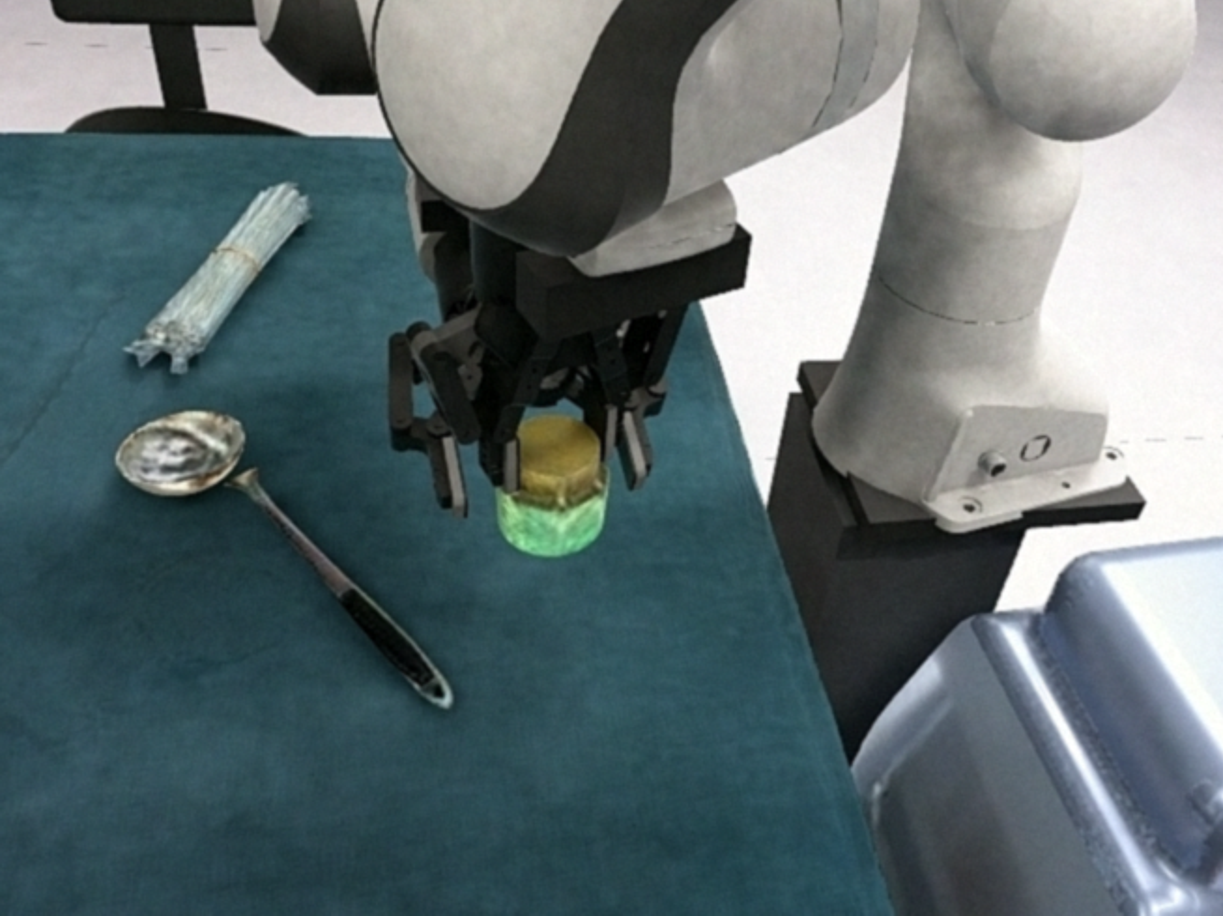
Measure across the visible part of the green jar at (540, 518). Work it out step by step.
Physical size ≈ 5.8 cm
Opposite edges: (499, 528), (605, 503)
Size in the image = √((605 − 499)² + (528 − 503)²) = 109 px
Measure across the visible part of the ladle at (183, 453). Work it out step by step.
Physical size ≈ 7.6 cm
Opposite edges: (118, 453), (241, 453)
Size in the image = 241 − 118 = 123 px
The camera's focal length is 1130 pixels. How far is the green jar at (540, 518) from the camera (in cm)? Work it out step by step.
Depth = focal length × physical size ÷ size in the image = 1130 × 5.8 ÷ 109 = 60.1 cm
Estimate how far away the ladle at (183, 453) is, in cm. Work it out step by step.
Depth = focal length × physical size ÷ size in the image = 1130 × 7.6 ÷ 123 = 69.8 cm
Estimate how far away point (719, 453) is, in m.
0.787
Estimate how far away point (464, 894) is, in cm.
52.6
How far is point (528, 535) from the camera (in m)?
0.571
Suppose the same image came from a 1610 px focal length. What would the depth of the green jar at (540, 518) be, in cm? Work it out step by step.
Depth = focal length × physical size ÷ size in the image = 1610 × 5.8 ÷ 109 = 85.7 cm
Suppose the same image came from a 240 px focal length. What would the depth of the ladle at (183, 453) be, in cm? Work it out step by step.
Depth = focal length × physical size ÷ size in the image = 240 × 7.6 ÷ 123 = 14.8 cm
